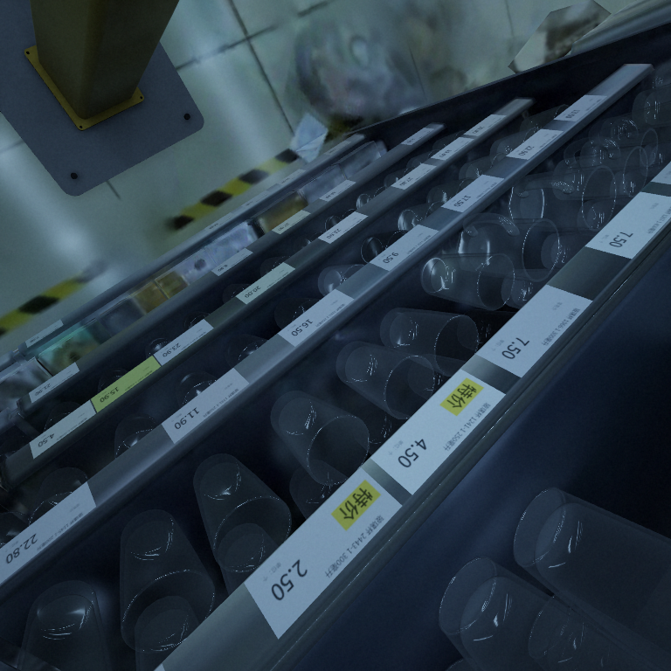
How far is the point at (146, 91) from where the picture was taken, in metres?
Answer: Roughly 1.175 meters.
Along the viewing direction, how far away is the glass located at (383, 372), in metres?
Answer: Roughly 0.427 meters.
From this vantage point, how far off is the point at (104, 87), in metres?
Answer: Roughly 0.911 meters.
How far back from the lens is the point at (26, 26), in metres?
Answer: Roughly 1.020 meters.
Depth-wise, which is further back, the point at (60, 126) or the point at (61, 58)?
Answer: The point at (60, 126).
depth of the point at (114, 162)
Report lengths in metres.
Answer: Roughly 1.168 meters.
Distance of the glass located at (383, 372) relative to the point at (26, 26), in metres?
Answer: Roughly 1.258 meters.
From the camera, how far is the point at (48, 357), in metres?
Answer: Roughly 1.021 meters.
